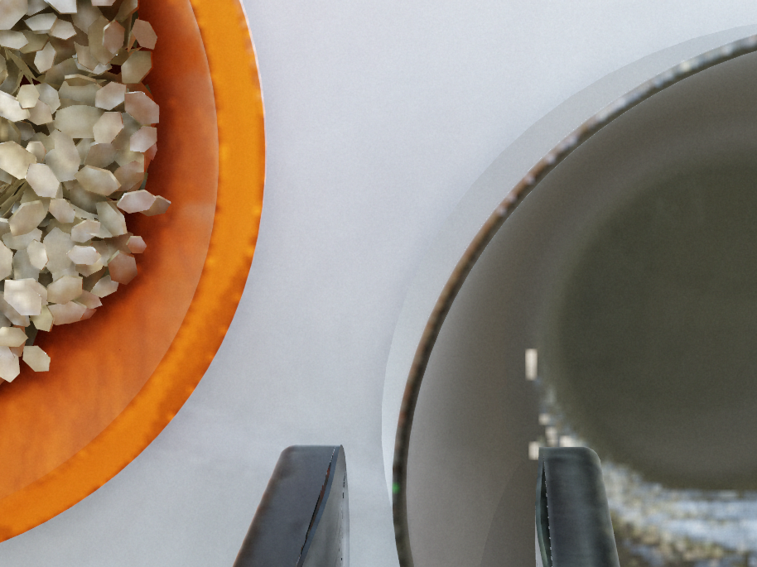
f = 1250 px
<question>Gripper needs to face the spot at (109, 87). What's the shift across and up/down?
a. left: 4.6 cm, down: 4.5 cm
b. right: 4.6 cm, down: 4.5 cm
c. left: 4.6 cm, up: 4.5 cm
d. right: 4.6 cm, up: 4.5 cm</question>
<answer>c.</answer>
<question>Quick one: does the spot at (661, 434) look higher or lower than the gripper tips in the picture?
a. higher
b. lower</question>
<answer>a.</answer>
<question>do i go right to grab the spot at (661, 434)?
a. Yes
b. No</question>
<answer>a.</answer>
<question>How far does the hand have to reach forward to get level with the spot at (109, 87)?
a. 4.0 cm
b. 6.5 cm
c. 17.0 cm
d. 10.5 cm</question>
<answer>a.</answer>
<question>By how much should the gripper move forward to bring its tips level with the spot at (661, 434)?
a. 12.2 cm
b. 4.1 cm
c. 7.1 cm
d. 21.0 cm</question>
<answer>c.</answer>
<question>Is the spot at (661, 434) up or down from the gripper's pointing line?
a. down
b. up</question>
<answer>a.</answer>
